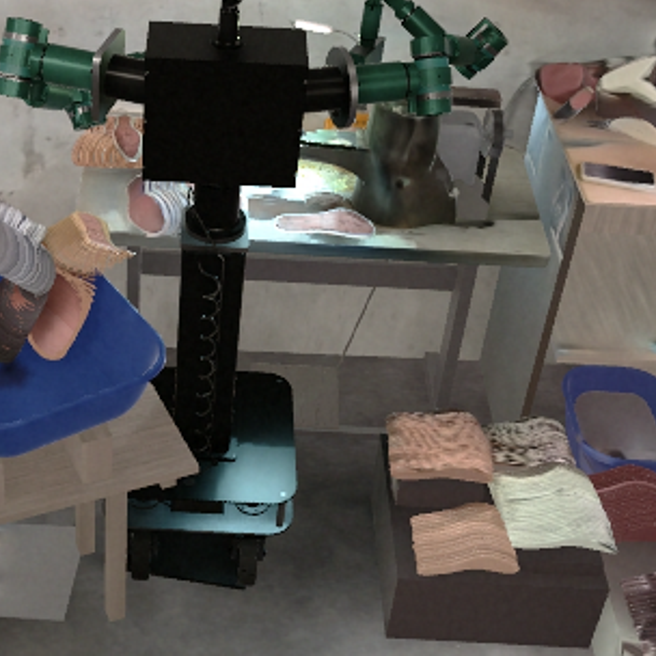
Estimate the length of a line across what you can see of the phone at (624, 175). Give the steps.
Actual span ≈ 17.6 cm
Opposite edges: (580, 170), (655, 180)
Span in pixels = √((655 - 580)² + (180 - 170)²) = 76 px
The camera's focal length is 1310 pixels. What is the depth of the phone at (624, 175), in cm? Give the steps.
Depth = focal length · actual span / span in pixels = 1310 · 17.6 / 76 = 303.4 cm
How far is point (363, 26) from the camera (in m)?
2.99
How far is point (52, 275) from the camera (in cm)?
300.2
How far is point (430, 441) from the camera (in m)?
3.31
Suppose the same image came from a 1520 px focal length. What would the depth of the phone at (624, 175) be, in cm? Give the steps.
Depth = focal length · actual span / span in pixels = 1520 · 17.6 / 76 = 352.0 cm
